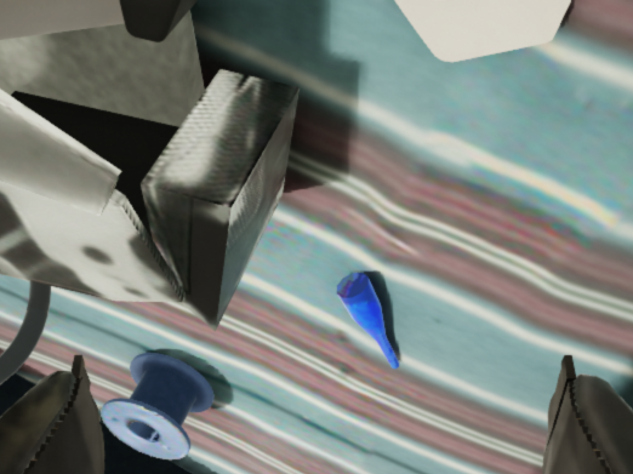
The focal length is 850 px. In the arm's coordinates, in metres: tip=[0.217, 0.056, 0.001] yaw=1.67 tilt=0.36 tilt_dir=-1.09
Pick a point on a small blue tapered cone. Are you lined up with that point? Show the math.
Small blue tapered cone: pixel (354, 291)
Going straight down, the gripper lands at: (482, 17)
Error right in the image ≈ -0.020 m
Error up in the image ≈ -0.077 m
Image right, in the arm's axes = (cos(yaw), sin(yaw)) = (cos(1.67), sin(1.67)) = (-0.099, 0.995)
Image up, in the arm's axes = (-sin(yaw), cos(yaw)) = (-0.995, -0.099)
Move = error right × image right + error up × image up = -0.020 × (-0.099, 0.995) + (-0.077) × (-0.995, -0.099) = (0.079, -0.012) m
Target = tip + move = (0.217, 0.056) + (0.079, -0.012) = (0.296, 0.044) m
Length of the move = √(0.079² + (-0.012)²) = 0.080 m
Lined up (within 0.02 m)? 0.080 ≥ 0.02, so no
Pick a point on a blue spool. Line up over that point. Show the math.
Blue spool: pixel (152, 430)
Going straight down, the gripper lands at: (482, 17)
Error right in the image ≈ -0.083 m
Error up in the image ≈ -0.160 m
Image right, in the arm's axes = (cos(yaw), sin(yaw)) = (cos(1.67), sin(1.67)) = (-0.099, 0.995)
Image up, in the arm's axes = (-sin(yaw), cos(yaw)) = (-0.995, -0.099)
Move = error right × image right + error up × image up = -0.083 × (-0.099, 0.995) + (-0.160) × (-0.995, -0.099) = (0.167, -0.067) m
Target = tip + move = (0.217, 0.056) + (0.167, -0.067) = (0.384, -0.011) m
Length of the move = √(0.167² + (-0.067)²) = 0.180 m
Already lined up (within 0.02 m)? 0.180 ≥ 0.02, so no
